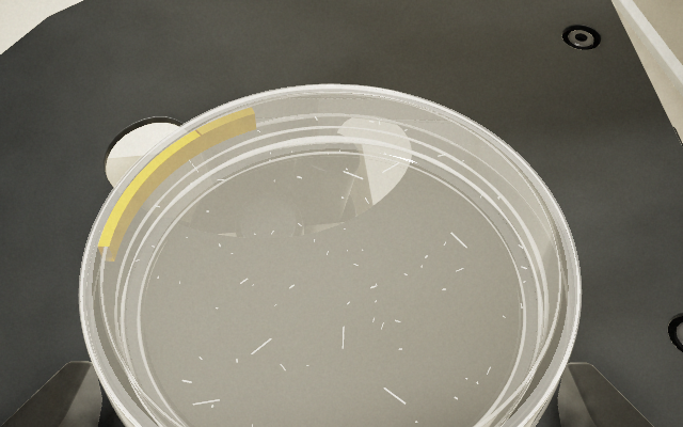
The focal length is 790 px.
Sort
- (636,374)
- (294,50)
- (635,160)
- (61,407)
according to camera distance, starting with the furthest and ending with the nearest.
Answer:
1. (294,50)
2. (635,160)
3. (636,374)
4. (61,407)

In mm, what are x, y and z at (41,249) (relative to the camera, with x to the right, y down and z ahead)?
(-65, 8, 172)

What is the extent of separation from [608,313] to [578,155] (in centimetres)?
4.4

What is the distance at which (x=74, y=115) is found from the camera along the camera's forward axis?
197 mm

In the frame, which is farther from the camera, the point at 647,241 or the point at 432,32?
the point at 432,32

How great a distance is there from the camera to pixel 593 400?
12.4 centimetres

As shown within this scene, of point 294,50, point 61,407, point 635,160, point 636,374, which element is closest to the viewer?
point 61,407

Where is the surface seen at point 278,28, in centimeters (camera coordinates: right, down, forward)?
(-1.8, -5.1, 21.9)

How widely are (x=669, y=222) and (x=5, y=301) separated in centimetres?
14.4

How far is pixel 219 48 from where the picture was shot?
213 mm

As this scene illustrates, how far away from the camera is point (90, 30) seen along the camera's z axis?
0.218 metres

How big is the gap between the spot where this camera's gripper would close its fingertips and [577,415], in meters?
0.043

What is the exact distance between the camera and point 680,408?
149 millimetres

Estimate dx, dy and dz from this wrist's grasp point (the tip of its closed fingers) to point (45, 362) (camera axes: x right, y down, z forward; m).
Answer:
(-0.055, -0.001, 0.016)

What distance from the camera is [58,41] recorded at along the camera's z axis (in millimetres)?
215

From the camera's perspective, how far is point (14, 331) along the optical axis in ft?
0.523

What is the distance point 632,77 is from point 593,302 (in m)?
0.073

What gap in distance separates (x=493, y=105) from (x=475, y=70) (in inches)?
0.52

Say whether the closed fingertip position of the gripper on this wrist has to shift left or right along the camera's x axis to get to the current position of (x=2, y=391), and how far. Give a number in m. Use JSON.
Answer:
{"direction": "left", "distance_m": 0.062}

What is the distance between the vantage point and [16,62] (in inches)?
8.26

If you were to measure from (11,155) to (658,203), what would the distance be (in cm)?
15.2

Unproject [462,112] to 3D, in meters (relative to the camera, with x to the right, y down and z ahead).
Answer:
(0.030, -0.025, 0.198)

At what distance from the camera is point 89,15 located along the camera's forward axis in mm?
222

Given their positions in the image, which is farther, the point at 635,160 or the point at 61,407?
the point at 635,160

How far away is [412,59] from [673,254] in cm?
8.3

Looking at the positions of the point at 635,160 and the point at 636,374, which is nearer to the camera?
the point at 636,374
